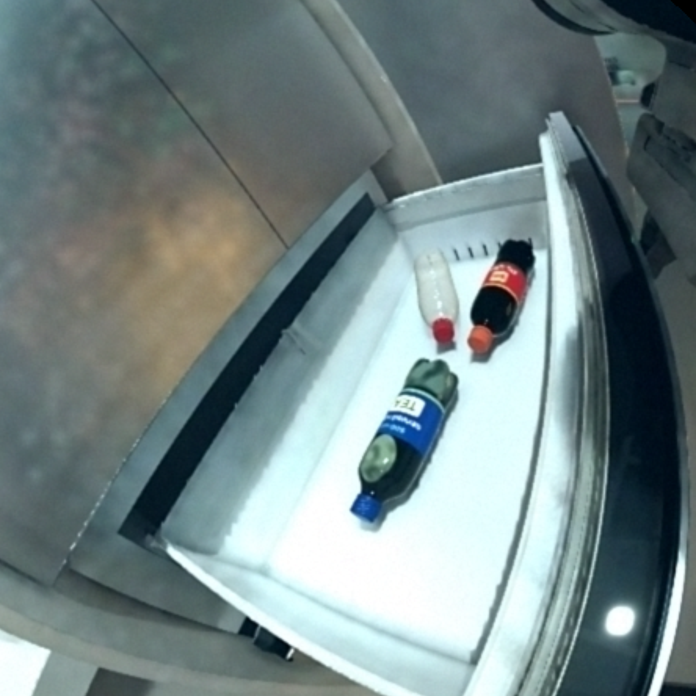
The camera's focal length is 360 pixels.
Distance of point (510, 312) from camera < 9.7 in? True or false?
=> False.
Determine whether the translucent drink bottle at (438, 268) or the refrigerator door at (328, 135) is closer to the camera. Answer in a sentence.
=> The refrigerator door is the nearer one.
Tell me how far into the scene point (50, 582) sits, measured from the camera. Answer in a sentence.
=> It's 6.5 in away.
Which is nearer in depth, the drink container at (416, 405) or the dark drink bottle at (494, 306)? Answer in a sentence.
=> That would be the drink container.
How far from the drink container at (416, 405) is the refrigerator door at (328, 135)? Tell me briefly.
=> About 15.7 in.
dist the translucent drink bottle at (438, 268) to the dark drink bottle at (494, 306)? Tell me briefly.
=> approx 6.3 in
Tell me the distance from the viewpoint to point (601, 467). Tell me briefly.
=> Roughly 4.2 in.
